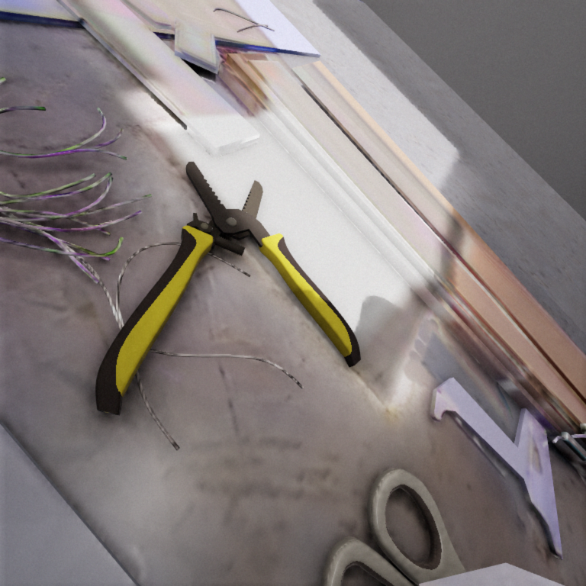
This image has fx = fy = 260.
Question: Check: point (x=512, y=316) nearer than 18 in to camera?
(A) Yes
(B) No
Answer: A

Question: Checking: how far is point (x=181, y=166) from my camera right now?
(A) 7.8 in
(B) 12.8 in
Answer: A

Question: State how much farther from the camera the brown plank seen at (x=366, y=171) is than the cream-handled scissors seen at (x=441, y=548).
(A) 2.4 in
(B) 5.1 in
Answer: B

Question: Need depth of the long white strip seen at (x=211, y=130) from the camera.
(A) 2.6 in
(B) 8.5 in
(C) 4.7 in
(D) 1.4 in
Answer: B

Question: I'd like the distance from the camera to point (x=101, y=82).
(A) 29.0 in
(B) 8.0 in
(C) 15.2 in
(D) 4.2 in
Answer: B

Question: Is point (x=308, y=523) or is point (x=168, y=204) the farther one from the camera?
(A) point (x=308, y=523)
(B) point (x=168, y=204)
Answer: B

